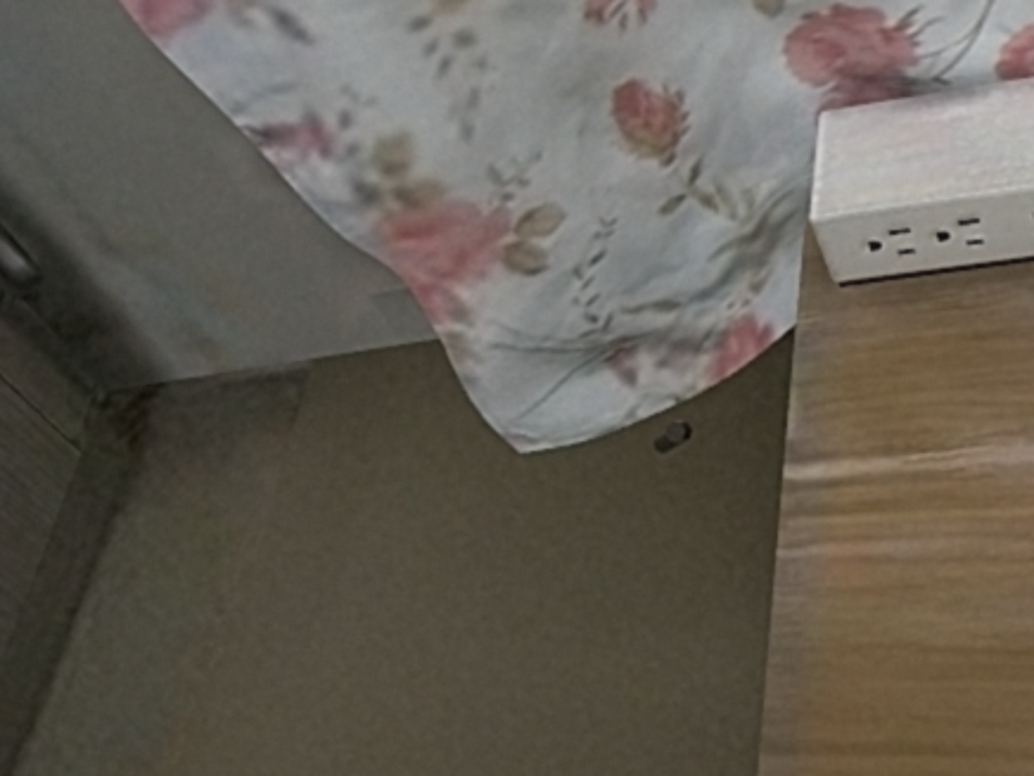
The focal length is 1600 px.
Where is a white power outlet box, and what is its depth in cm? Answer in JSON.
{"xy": [1020, 198], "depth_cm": 66.9}
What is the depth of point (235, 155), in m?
1.843
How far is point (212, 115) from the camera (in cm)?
179.8
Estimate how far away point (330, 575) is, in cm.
187.2
